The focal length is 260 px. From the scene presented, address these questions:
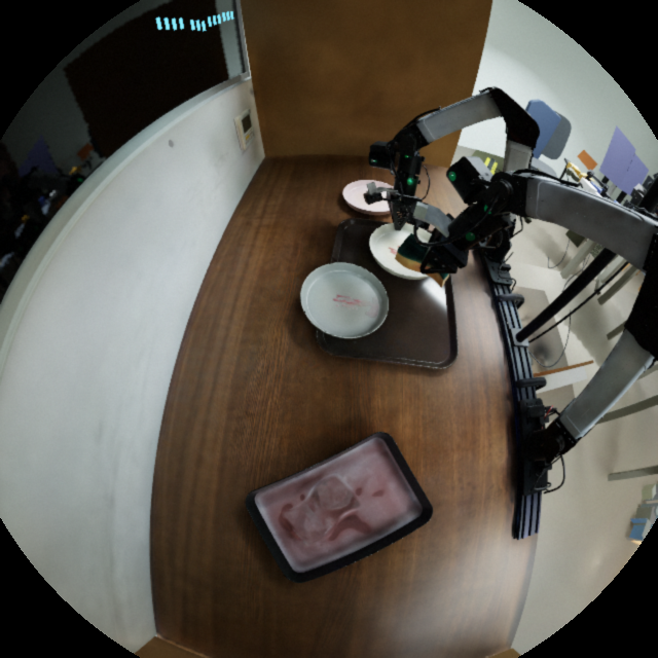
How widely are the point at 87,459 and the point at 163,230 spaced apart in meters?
0.43

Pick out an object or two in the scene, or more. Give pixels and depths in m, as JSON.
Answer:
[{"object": "pale blue grey plate", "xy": [332, 298], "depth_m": 0.549}, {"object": "black tray", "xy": [364, 492], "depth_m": 0.378}]

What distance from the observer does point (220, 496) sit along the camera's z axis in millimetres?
380

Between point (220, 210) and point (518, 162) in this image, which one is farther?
point (220, 210)

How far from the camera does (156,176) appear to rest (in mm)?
356

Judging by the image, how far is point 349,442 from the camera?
1.415ft

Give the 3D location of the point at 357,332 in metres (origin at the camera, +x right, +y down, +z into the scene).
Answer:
(0.056, 0.007, 0.520)

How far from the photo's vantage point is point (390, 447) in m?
0.41

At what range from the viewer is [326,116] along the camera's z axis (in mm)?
748

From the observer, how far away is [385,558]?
326mm

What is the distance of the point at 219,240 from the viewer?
26.30 inches

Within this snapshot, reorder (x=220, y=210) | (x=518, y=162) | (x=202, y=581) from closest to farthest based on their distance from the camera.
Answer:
(x=202, y=581) → (x=518, y=162) → (x=220, y=210)

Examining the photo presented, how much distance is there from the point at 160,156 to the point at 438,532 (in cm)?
86.8

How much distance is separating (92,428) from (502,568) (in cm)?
77.8

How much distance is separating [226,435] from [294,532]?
21.6 cm

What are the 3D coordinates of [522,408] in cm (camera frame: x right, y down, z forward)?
(39.3, 16.2, 41.1)

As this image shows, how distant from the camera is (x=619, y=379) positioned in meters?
0.17

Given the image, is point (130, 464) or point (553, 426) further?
point (130, 464)
